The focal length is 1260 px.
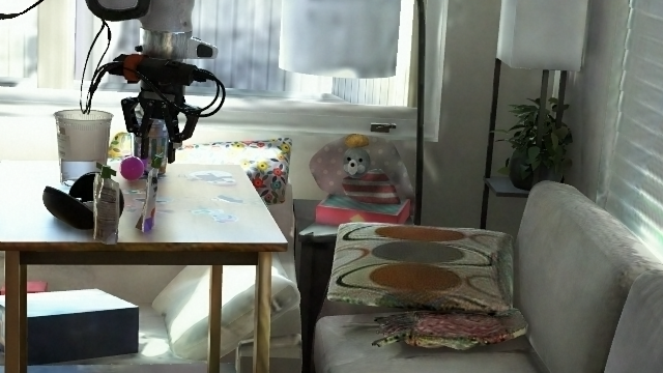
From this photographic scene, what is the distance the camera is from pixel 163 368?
117.33 inches

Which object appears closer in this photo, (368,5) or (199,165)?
(199,165)

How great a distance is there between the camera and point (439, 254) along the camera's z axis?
339.9 cm

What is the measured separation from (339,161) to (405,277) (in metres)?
0.653

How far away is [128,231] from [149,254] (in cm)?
5.4

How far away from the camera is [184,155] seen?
3716mm

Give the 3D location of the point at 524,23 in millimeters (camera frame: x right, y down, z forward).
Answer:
(577, -487, 3750)

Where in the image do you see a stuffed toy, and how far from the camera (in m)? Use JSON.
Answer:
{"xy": [368, 182], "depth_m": 3.840}

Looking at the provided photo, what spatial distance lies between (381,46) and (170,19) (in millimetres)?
1644

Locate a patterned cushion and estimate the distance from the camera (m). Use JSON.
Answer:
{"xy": [386, 271], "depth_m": 3.381}

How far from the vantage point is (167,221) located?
2245 mm

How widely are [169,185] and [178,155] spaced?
1227 mm

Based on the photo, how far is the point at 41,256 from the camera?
214.0cm

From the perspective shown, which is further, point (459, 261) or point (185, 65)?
point (459, 261)

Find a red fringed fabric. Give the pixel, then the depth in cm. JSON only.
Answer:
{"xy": [435, 332], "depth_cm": 321.0}

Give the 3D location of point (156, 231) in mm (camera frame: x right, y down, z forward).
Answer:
(-302, 78, 2175)

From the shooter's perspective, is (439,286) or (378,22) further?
(378,22)

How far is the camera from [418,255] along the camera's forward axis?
3.399m

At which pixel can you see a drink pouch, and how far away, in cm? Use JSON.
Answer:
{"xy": [104, 206], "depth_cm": 206.6}

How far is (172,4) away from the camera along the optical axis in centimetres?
206.7

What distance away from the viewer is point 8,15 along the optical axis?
2129 millimetres

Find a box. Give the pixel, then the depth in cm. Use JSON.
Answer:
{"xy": [53, 325], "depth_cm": 305.6}

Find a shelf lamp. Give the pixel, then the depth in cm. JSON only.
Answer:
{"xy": [537, 23], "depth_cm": 375.3}
